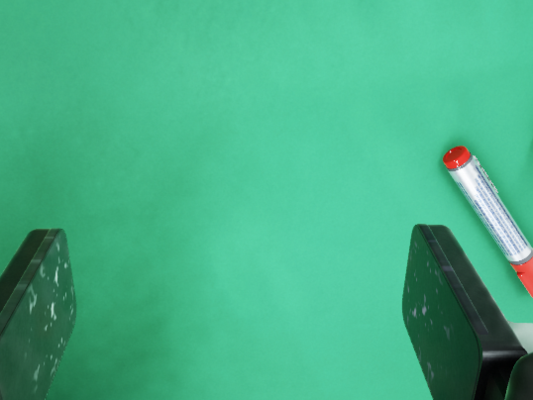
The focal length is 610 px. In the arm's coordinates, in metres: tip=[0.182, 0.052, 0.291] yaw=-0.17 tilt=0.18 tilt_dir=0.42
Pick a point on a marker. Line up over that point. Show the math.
Marker: pixel (482, 186)
Going straight down, the gripper lands at: (180, 74)
Error right in the image ≈ 0.183 m
Error up in the image ≈ -0.069 m
Image right, in the arm's axes = (cos(yaw), sin(yaw)) = (cos(-0.17), sin(-0.17)) = (0.986, -0.169)
Image up, in the arm's axes = (-sin(yaw), cos(yaw)) = (0.169, 0.986)
Move = error right · image right + error up · image up = 0.183 · (0.986, -0.169) + (-0.069) · (0.169, 0.986) = (0.169, -0.099) m
New position = tip + move = (0.182, 0.052) + (0.169, -0.099) = (0.351, -0.047) m
Length of the move = √(0.169² + (-0.099)²) = 0.196 m
Lined up before moving (within 0.02 m)? 0.196 ≥ 0.02, so no
